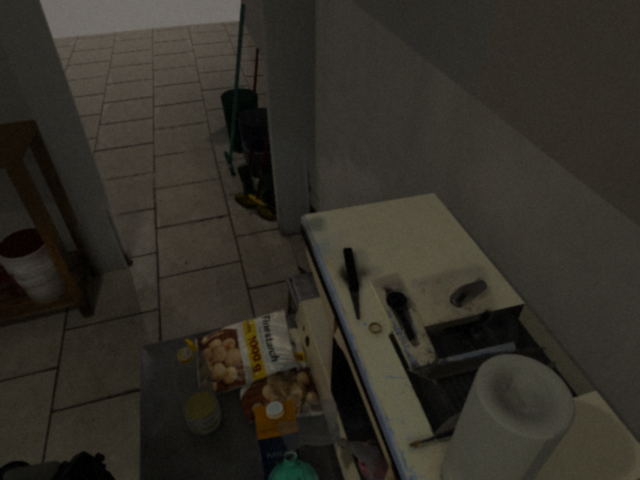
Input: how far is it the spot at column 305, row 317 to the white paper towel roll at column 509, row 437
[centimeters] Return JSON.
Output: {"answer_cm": 77.4}
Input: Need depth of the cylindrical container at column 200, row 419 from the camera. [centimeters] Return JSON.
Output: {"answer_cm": 100.2}
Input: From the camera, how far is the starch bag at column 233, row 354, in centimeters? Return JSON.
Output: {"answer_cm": 114.2}
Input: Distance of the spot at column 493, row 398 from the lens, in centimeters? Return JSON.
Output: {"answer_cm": 48.0}
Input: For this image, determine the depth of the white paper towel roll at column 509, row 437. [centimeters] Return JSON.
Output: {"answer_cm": 46.2}
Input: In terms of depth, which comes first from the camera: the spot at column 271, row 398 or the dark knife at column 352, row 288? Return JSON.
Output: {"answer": "dark knife at column 352, row 288"}
